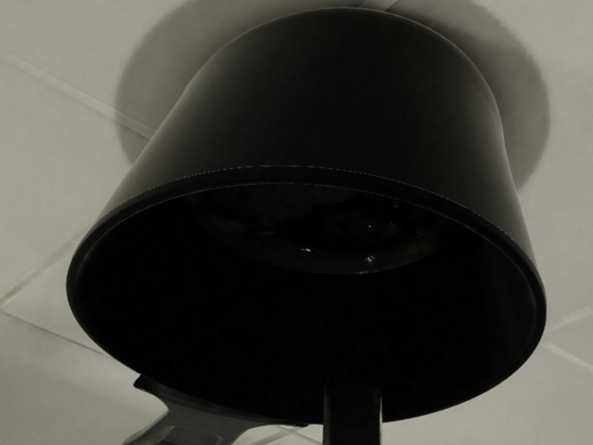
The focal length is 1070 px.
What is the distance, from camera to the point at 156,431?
0.870 ft

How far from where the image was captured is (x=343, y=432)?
0.142 metres

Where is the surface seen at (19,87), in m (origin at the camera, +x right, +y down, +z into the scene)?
(-0.059, -0.029, 0.230)

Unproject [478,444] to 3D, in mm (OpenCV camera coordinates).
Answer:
(61, 74, 355)

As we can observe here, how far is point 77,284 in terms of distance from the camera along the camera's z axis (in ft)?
0.662

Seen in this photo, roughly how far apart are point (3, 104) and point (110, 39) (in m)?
0.037

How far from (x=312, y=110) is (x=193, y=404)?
9.3 centimetres

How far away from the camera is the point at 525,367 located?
0.304 m

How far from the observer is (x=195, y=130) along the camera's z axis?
180 millimetres

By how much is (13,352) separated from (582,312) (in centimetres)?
17.9

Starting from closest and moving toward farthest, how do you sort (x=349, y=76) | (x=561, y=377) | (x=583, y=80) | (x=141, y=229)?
(x=349, y=76), (x=583, y=80), (x=141, y=229), (x=561, y=377)

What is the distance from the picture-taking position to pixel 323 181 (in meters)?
0.161

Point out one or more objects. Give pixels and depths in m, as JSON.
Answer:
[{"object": "black container", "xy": [362, 228], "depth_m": 0.240}]

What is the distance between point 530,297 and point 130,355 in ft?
0.289

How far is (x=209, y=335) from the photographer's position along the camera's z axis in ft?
0.804

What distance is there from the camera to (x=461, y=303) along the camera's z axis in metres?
0.227

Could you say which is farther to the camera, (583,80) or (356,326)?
(356,326)

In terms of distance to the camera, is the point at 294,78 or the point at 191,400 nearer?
the point at 294,78
